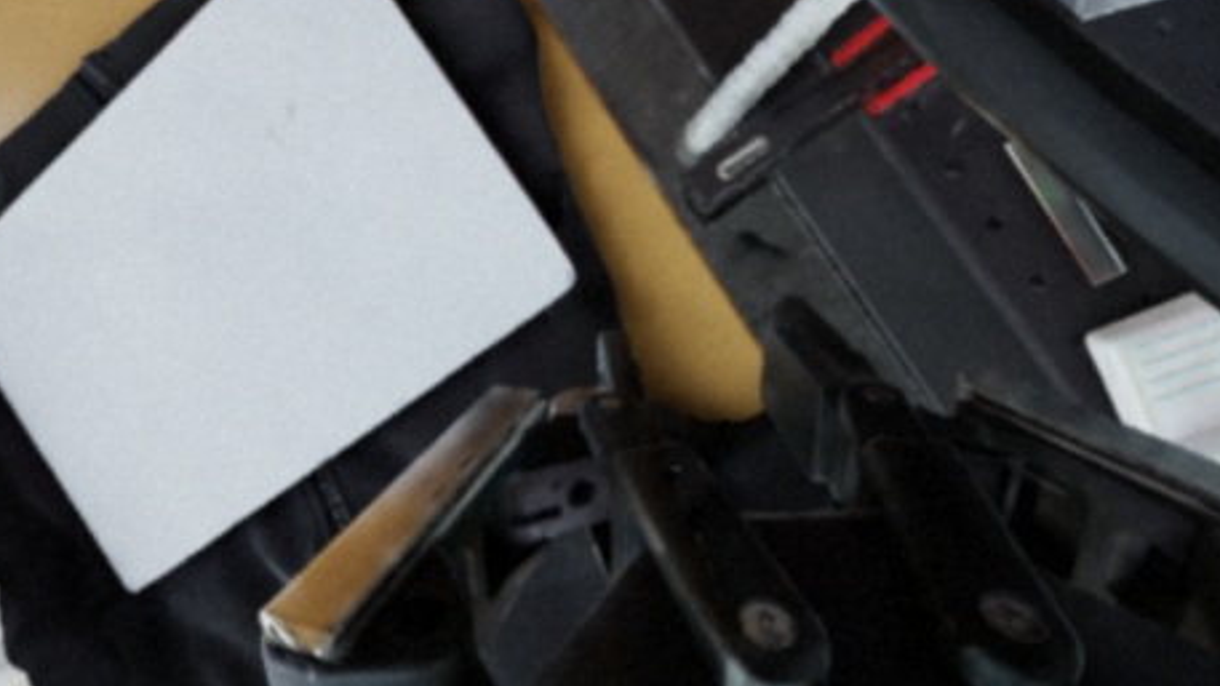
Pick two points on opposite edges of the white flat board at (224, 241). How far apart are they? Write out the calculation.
Real size ≈ 19.9 cm
Edges: (121, 93), (360, 434)
Apparent size = sqrt((360 - 121)^2 + (434 - 93)^2) = 416 px
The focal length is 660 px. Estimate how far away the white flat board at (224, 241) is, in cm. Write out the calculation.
Distance from the camera = focal length * real size / apparent size = 660 * 19.9 / 416 = 31.6 cm
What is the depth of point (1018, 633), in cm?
6.6
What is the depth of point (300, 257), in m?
0.301
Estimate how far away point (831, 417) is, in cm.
13.0
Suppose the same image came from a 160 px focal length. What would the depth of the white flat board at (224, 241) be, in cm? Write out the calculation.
Distance from the camera = focal length * real size / apparent size = 160 * 19.9 / 416 = 7.7 cm
